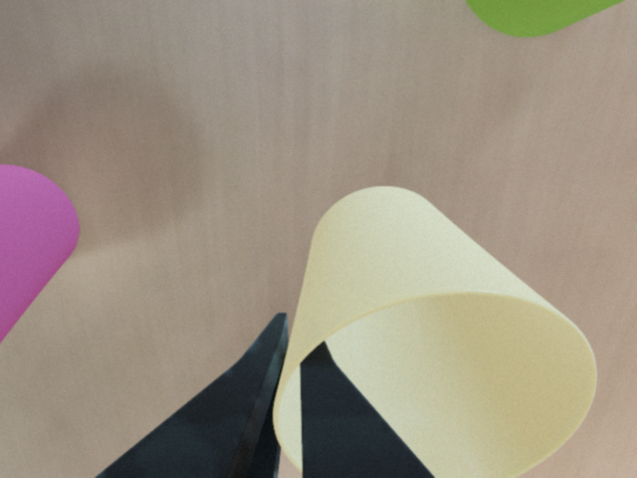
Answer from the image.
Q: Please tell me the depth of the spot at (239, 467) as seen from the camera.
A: 62 millimetres
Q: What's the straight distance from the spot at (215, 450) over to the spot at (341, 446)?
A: 19 millimetres
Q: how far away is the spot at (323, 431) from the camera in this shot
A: 64 millimetres
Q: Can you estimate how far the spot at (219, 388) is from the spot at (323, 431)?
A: 24 millimetres
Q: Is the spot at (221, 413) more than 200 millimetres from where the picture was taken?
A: No
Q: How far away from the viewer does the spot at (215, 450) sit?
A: 60 millimetres
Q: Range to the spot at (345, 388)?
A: 77 millimetres
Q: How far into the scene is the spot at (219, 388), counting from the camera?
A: 77 millimetres
